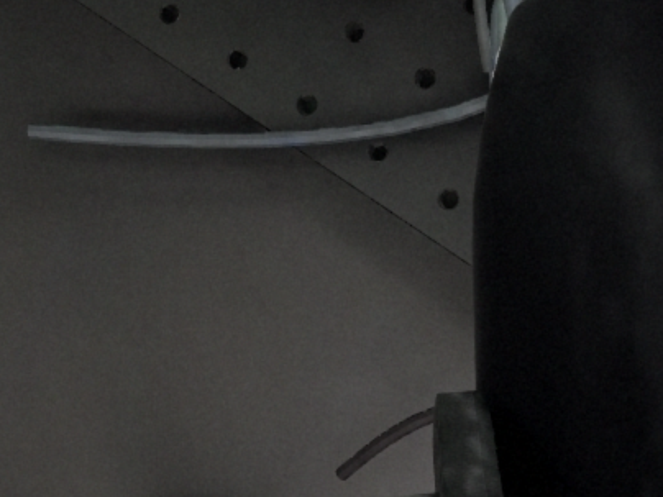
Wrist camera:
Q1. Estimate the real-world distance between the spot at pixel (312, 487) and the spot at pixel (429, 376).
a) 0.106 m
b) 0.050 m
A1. b

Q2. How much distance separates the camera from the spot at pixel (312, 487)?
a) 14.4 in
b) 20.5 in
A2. a

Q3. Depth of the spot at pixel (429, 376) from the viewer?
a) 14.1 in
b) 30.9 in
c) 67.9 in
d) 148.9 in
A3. a

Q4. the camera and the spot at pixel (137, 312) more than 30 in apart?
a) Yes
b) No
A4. b

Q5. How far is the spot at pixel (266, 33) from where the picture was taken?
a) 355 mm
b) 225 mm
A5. a

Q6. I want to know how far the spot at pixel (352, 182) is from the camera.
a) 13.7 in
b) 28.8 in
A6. a

